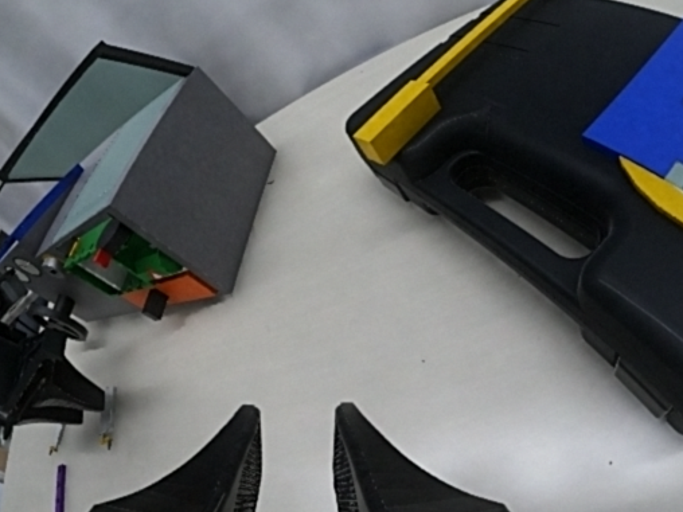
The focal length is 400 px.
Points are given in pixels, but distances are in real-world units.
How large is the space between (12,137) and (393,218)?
1.774ft

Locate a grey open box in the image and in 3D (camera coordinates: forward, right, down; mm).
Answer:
(194,159), at (302, -117, -80)

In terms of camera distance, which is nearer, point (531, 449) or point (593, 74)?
point (531, 449)

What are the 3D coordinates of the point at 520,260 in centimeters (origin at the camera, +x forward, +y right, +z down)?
(16.3, 7.8, 0.1)

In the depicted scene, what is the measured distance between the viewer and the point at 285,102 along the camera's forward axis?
46.3 cm

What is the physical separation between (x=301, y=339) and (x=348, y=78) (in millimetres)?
309

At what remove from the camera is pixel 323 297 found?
26.3 cm

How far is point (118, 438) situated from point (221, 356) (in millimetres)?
140

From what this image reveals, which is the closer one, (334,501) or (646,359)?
(646,359)

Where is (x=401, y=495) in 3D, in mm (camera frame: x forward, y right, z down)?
(62, 11, 43)

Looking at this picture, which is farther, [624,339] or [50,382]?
[50,382]

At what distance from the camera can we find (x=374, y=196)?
292 mm

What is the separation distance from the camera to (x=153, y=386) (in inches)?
12.02

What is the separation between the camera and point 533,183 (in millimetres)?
181

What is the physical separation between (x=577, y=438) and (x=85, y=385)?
1.198 ft

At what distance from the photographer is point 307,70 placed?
17.06 inches

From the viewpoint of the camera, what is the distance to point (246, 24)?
15.01 inches

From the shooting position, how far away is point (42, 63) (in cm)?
35.6
